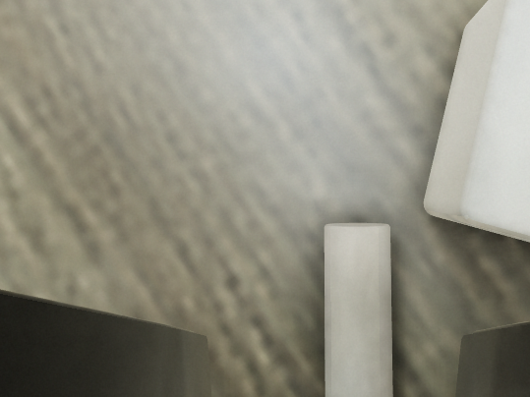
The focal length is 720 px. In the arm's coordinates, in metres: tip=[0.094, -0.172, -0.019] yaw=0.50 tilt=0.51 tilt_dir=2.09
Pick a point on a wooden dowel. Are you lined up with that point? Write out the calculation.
Wooden dowel: pixel (368, 255)
Spot straight below the gripper: (333, 361)
Error right in the picture ≈ 0.004 m
Error up in the picture ≈ 0.014 m
Picture right, in the arm's axes = (cos(yaw), sin(yaw)) = (cos(0.50), sin(0.50)) = (0.878, 0.479)
Picture up, in the arm's axes = (-sin(yaw), cos(yaw)) = (-0.479, 0.878)
Move = error right * picture right + error up * picture up = 0.004 * (0.878, 0.479) + 0.014 * (-0.479, 0.878) = (-0.003, 0.014) m
New position = tip + move = (0.094, -0.172) + (-0.003, 0.014) = (0.091, -0.158) m
Length of the move = sqrt((-0.003)^2 + 0.014^2) = 0.014 m
Lined up (within 0.02 m)? 0.014 < 0.02, so yes
